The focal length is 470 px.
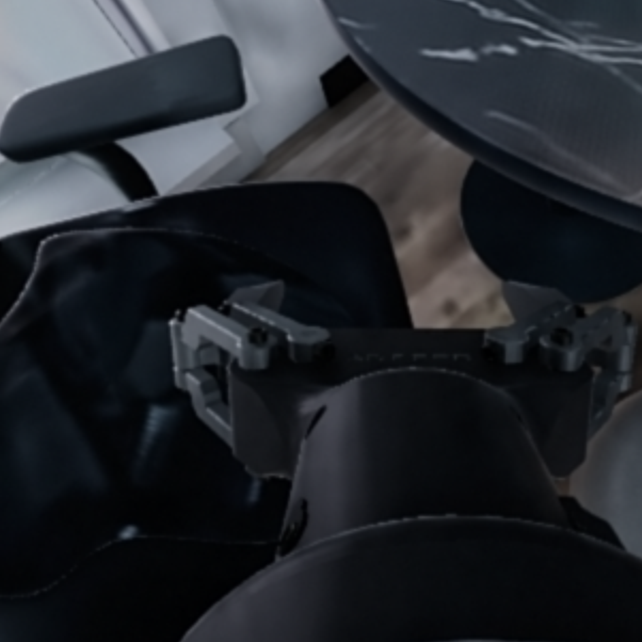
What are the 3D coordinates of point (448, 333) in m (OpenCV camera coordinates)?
(0.039, 0.001, 0.139)

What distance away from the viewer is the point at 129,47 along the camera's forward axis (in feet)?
3.43

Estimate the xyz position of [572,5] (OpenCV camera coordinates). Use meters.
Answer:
(0.177, -0.223, 0.274)

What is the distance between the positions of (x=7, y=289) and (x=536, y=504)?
69.5cm

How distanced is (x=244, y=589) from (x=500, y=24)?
1.169ft

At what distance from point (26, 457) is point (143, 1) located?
0.66 m

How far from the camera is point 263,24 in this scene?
0.85 meters

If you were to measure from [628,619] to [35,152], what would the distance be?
0.57m

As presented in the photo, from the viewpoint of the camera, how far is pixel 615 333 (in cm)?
13.3

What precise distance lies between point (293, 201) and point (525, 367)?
49.0 cm

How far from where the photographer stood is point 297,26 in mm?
904

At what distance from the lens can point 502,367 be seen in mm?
118

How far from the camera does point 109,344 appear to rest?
0.54 metres

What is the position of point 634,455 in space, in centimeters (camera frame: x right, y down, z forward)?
(41.8, 16.2, 62.0)

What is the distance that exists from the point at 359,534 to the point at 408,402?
38 millimetres

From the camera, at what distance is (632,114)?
24.8 centimetres

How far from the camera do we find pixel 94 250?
1.940ft

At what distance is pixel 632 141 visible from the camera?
24.5 cm
